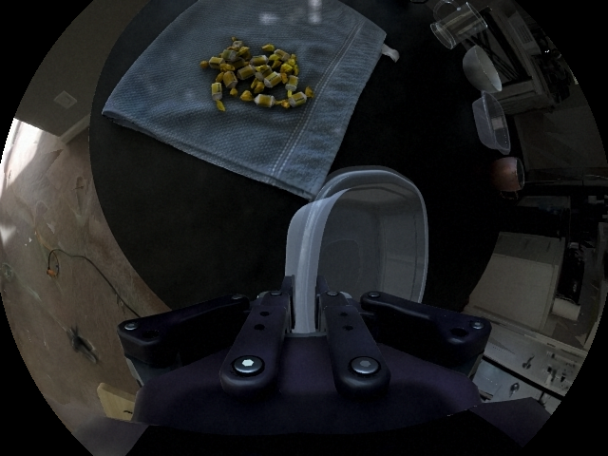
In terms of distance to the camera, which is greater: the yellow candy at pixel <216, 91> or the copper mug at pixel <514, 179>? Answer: The copper mug.
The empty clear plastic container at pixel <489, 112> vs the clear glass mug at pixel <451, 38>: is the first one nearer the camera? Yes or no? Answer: No.
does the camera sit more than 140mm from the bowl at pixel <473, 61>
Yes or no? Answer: Yes.
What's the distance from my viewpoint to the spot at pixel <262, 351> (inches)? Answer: 1.7in.
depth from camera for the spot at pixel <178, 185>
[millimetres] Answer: 226mm.
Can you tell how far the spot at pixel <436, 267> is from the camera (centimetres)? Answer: 36.5cm.
